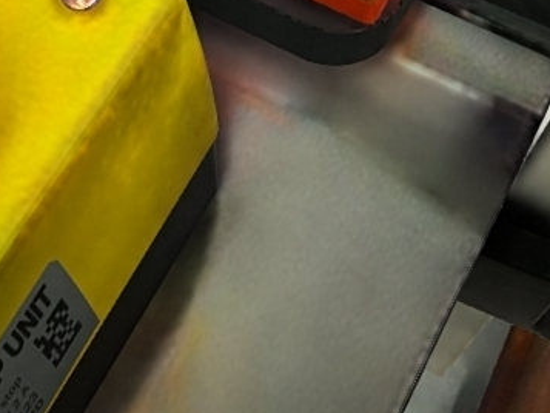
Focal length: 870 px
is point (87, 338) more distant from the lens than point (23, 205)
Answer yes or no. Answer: yes
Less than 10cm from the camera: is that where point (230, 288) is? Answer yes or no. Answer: no
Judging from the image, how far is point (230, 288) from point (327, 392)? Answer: 2.6cm
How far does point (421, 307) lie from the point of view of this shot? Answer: 16.5cm
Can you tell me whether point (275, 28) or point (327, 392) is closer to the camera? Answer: point (327, 392)
